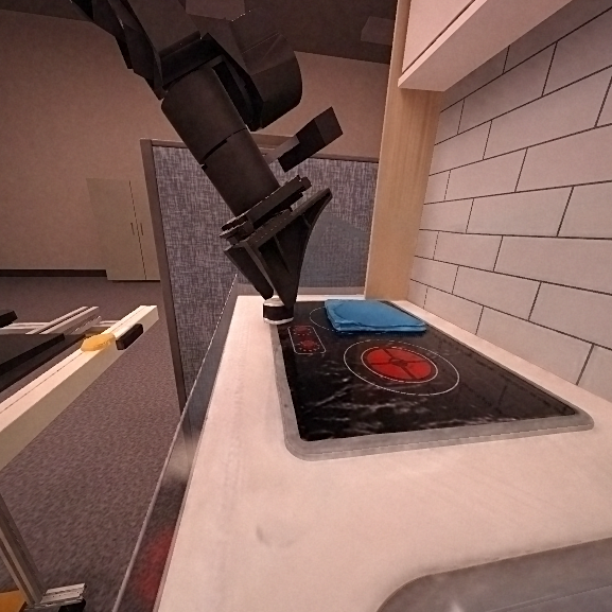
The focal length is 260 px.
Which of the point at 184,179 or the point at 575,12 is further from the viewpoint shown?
the point at 184,179

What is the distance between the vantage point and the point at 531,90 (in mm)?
244

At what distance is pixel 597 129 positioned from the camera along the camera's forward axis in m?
0.198

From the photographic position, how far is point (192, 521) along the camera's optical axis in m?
0.096

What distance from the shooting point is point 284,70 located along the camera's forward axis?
23.5 centimetres

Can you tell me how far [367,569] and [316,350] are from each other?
157mm

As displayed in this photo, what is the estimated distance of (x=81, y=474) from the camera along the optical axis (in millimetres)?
753

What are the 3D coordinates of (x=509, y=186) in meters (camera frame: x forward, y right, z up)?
(0.262, 0.197, 0.115)

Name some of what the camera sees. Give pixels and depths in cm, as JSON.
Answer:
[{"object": "cupboard door", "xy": [424, 20], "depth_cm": 29.1}, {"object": "blue cloth", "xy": [379, 318], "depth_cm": 30.4}]

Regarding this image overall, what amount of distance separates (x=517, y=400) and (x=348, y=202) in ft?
1.356

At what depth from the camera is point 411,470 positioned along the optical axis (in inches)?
4.87

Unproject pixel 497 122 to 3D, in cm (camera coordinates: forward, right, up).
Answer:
(27.6, 19.4, 18.5)

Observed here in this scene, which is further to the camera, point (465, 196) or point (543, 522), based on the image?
point (465, 196)

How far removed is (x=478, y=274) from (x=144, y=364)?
159.4cm

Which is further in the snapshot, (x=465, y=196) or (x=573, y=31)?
(x=465, y=196)

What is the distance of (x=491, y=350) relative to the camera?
26.1 centimetres

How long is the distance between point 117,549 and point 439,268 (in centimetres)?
93.3

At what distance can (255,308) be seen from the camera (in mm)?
363
